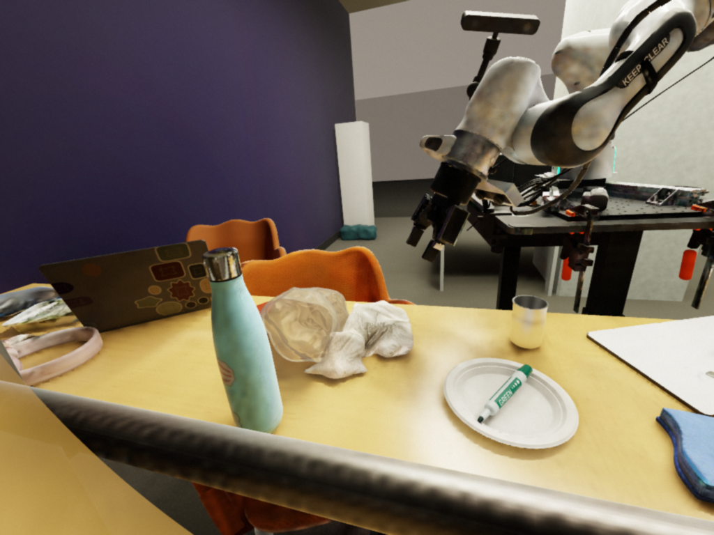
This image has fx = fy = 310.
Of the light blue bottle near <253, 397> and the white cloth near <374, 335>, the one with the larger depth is the white cloth.
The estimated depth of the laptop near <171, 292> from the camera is 75.0 cm.
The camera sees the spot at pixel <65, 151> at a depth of 124.5 cm.
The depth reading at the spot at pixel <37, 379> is 56.8 cm.
